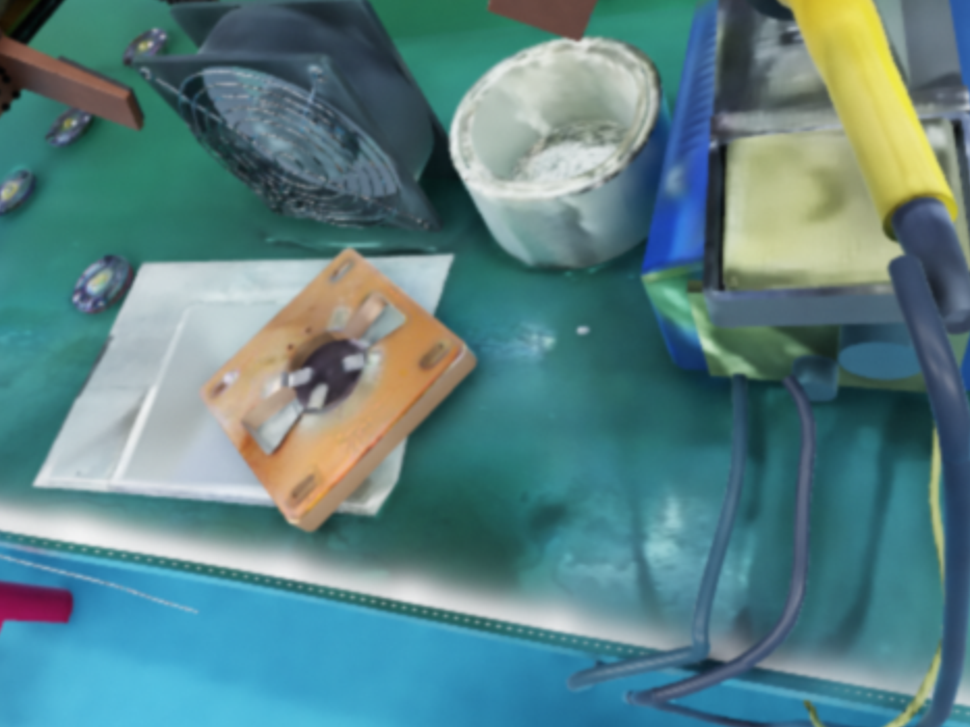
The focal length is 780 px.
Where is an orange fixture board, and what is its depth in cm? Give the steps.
Position in the image: (352, 320)
Edges: (249, 467), (415, 301)
Apparent size = sqrt((415 - 249)**2 + (467 - 301)**2) = 235 px
Real size ~ 10.8 cm
Distance = focal length * real size / apparent size = 780 * 10.8 / 235 = 35.8 cm
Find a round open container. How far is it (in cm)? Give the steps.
Position in the image: (522, 154)
Edges: (538, 45), (592, 265)
Apparent size = sqrt((592 - 538)**2 + (265 - 45)**2) = 227 px
Real size ~ 11.3 cm
Distance = focal length * real size / apparent size = 780 * 11.3 / 227 = 38.8 cm
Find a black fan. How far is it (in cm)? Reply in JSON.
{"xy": [287, 61], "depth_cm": 32.4}
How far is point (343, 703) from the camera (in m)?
0.969
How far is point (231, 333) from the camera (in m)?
0.423
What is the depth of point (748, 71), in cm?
27.2
